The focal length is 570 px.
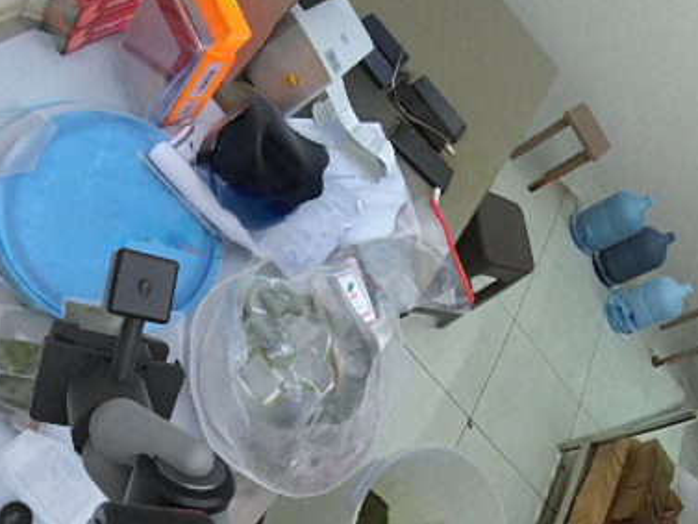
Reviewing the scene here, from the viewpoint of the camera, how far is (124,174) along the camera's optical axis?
0.745 meters

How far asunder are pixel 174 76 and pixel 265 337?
1.229ft

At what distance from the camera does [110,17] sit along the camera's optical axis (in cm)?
77.4

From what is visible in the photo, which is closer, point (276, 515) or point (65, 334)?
point (65, 334)

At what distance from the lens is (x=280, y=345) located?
0.643 m

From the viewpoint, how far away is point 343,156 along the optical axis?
1.014 meters

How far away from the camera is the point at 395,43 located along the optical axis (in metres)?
1.265

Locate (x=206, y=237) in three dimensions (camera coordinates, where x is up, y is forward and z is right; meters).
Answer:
(0.033, 0.801, -0.203)

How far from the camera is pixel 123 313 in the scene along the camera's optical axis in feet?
1.085

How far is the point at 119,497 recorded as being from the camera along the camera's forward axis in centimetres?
30.5

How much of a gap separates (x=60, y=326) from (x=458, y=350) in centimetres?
202.1

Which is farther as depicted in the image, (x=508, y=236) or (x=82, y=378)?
(x=508, y=236)

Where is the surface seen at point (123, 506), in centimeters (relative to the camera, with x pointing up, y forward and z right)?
(-11.9, 24.3, -10.5)

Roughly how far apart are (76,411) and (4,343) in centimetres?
34.2

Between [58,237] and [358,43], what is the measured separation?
590mm

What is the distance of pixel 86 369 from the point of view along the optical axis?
35.0 centimetres

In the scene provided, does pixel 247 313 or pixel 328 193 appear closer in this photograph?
pixel 247 313

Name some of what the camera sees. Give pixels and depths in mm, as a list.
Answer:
- large clear bag (213, 323): 621 mm
- orange clear plastic case (197, 41): 698 mm
- curled label strip (358, 147): 1045 mm
- red carton (63, 4): 687 mm
